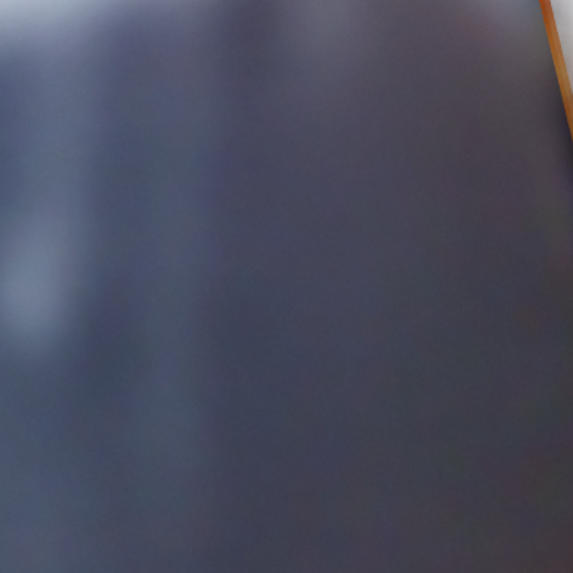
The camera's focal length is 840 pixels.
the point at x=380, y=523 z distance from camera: 2.6 inches
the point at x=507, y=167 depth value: 2.6 inches
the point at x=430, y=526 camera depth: 2.6 inches
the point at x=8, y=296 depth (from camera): 2.6 inches
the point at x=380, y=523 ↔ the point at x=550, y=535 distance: 0.5 inches
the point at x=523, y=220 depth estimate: 2.6 inches
